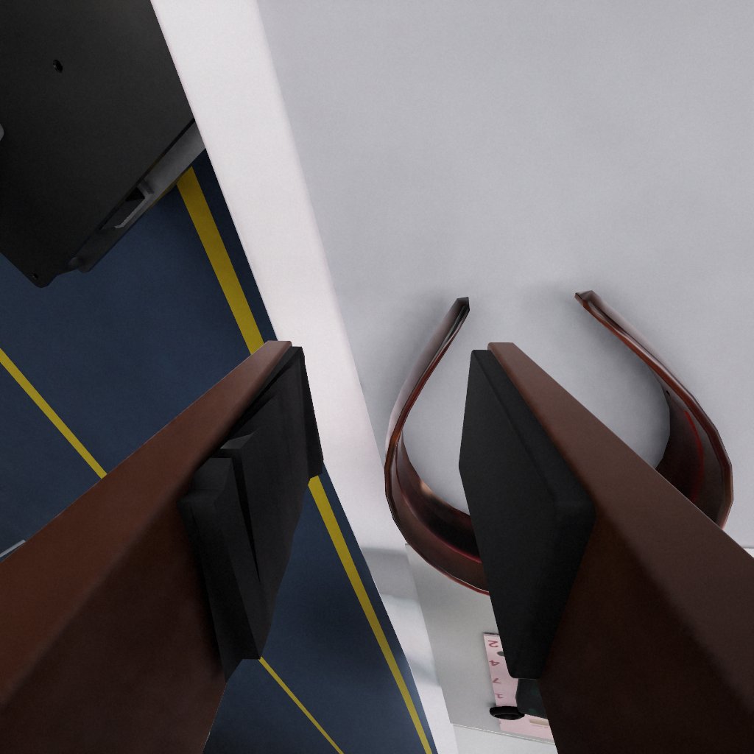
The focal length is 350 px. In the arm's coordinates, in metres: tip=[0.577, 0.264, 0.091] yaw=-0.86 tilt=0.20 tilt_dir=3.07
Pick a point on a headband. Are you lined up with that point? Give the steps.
Headband: pixel (436, 540)
Going straight down, the gripper lands at: (424, 269)
Error right in the image ≈ 0.017 m
Error up in the image ≈ -0.131 m
Image right, in the arm's axes = (cos(yaw), sin(yaw)) = (cos(-0.86), sin(-0.86)) = (0.652, -0.758)
Image up, in the arm's axes = (-sin(yaw), cos(yaw)) = (0.758, 0.652)
Move = error right * image right + error up * image up = 0.017 * (0.652, -0.758) + (-0.131) * (0.758, 0.652) = (-0.088, -0.098) m
New position = tip + move = (0.577, 0.264) + (-0.088, -0.098) = (0.489, 0.166) m
Length of the move = sqrt((-0.088)^2 + (-0.098)^2) = 0.132 m
Lined up (within 0.02 m)? 0.132 >= 0.02, so no
